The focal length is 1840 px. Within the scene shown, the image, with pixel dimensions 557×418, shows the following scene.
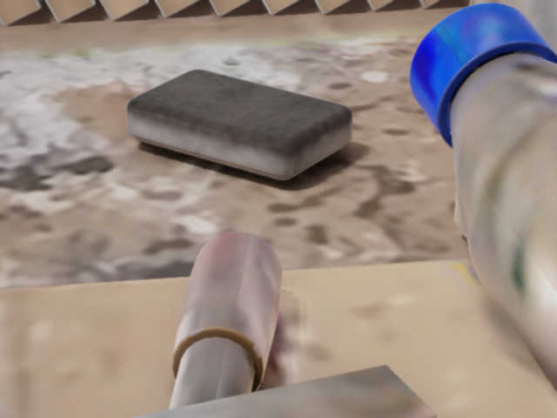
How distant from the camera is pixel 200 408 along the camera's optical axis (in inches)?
10.84

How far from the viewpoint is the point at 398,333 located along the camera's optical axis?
330 mm

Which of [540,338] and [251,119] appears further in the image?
[251,119]

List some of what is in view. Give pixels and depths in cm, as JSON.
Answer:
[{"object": "dark grey sanding block", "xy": [304, 137], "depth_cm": 47.6}, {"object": "pale cylinder", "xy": [212, 356], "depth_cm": 29.5}]

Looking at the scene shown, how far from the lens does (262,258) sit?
329 millimetres

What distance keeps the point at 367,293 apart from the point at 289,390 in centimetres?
6.9

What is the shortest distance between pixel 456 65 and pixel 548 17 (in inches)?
1.58

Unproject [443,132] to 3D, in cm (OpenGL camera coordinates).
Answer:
(3.3, 1.5, -37.0)

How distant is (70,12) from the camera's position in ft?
1.942

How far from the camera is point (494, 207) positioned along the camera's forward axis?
330 mm

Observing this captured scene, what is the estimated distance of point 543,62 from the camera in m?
0.357

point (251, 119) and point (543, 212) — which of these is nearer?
point (543, 212)

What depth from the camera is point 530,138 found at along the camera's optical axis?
1.082ft

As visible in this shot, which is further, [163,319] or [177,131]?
[177,131]

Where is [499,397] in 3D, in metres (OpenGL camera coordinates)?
(0.037, -0.031, -0.307)

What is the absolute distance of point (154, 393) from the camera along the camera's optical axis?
0.309 metres
